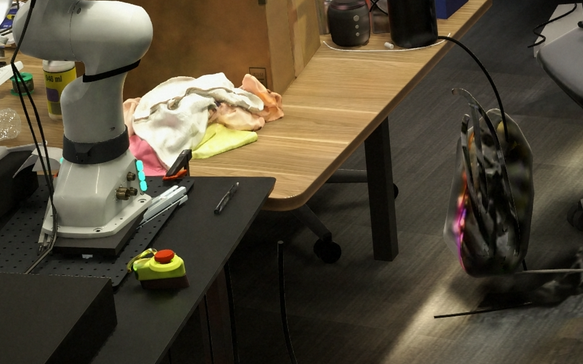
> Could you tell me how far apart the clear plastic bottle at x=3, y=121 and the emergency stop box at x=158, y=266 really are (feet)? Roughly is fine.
Approx. 3 feet.
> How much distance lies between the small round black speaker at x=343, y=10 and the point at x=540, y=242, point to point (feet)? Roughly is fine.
Approx. 3 feet.
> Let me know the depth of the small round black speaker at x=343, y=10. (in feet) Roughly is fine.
Approx. 16 feet.
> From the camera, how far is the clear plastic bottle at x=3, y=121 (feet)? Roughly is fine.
Approx. 15 feet.
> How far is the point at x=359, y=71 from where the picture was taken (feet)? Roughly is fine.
Approx. 15 feet.
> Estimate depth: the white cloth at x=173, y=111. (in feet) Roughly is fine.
Approx. 14 feet.
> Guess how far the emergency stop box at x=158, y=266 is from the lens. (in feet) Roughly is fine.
Approx. 12 feet.
